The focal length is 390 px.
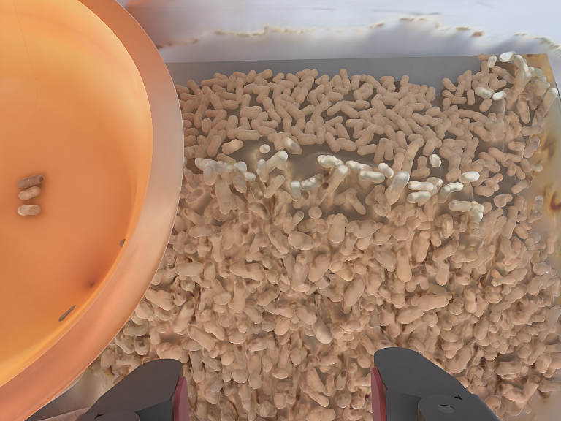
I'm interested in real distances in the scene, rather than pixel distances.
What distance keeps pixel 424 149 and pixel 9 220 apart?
533 millimetres

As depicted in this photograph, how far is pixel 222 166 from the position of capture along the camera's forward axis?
1.407ft

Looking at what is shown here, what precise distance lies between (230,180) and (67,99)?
275mm

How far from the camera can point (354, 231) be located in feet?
1.377

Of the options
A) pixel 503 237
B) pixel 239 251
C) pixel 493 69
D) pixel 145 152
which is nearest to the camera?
pixel 145 152

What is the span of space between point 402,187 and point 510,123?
31.5 centimetres

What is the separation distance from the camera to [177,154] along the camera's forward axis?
35.2cm

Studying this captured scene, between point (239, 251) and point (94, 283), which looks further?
point (94, 283)

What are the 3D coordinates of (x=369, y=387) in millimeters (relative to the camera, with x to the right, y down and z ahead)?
(108, 215, 467)

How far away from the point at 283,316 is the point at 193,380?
0.129m

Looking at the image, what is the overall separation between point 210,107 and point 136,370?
408 mm

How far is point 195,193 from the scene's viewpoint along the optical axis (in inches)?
16.97

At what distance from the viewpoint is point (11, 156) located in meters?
0.518

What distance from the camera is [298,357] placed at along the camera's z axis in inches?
18.18

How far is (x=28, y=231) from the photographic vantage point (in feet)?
1.625

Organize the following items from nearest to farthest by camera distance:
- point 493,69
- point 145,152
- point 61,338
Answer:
point 61,338 < point 145,152 < point 493,69

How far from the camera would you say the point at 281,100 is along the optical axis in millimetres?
529

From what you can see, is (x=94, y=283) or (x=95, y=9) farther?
(x=94, y=283)

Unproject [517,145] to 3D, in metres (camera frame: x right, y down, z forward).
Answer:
(0.359, -0.099, 0.583)

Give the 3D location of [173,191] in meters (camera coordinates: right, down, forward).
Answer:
(-0.094, -0.017, 0.339)

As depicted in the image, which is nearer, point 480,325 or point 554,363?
point 480,325

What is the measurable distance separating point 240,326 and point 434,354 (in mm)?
245

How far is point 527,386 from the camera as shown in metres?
0.520
